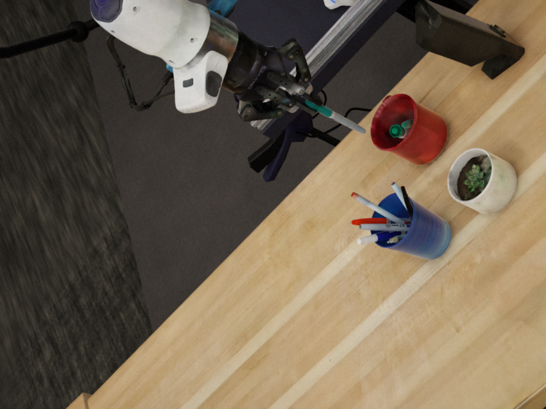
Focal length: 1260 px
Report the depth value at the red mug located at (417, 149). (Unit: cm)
Roughly 183 centimetres from the viewpoint.

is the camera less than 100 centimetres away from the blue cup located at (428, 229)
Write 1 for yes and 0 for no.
0

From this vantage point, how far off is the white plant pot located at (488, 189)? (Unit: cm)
Looks like 170 centimetres.

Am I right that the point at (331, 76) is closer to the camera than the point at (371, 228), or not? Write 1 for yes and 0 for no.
0

